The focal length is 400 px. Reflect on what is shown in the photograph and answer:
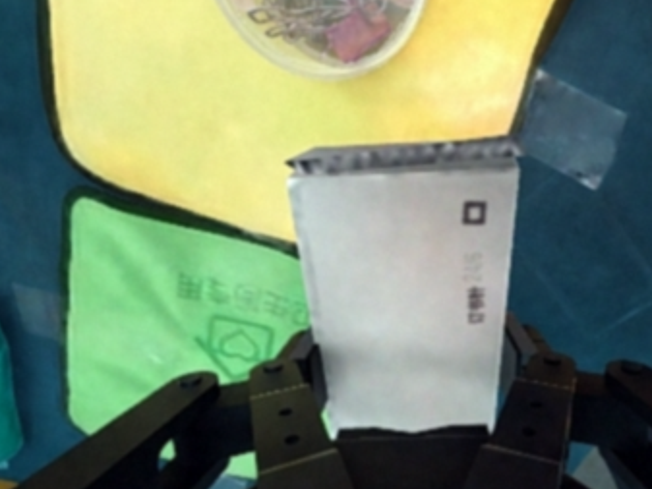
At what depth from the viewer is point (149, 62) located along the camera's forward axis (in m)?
0.290

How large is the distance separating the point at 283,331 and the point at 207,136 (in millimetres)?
163

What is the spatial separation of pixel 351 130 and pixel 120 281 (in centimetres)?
22.2

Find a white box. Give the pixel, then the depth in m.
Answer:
[393,356], 0.123 m

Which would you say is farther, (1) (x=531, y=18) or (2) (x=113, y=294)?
(2) (x=113, y=294)

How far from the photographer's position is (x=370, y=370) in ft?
0.416

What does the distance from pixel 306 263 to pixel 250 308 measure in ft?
0.826

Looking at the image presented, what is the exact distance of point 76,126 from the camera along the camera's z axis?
1.051 feet

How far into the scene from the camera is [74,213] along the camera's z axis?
351 mm

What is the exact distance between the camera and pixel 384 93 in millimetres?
261

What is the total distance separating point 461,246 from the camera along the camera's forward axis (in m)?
0.103

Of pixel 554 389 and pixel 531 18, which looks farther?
pixel 531 18

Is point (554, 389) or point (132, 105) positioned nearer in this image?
point (554, 389)

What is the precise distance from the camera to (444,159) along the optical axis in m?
0.096

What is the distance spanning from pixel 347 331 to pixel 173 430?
49 mm

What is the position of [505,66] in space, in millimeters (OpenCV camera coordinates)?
(115, -111, 236)

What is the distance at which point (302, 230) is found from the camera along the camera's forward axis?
0.111 metres

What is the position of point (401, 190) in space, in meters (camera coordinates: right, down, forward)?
(0.020, -0.013, 0.100)
